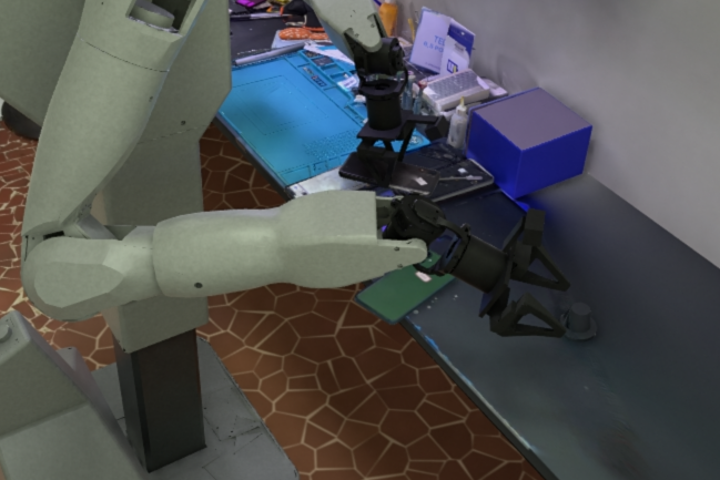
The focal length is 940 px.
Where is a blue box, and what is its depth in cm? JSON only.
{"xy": [502, 130], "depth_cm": 165.3}
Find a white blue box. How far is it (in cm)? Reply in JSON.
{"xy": [458, 39], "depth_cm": 189.5}
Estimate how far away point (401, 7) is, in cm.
212.3
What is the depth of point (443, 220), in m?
1.143
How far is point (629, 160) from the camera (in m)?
1.650
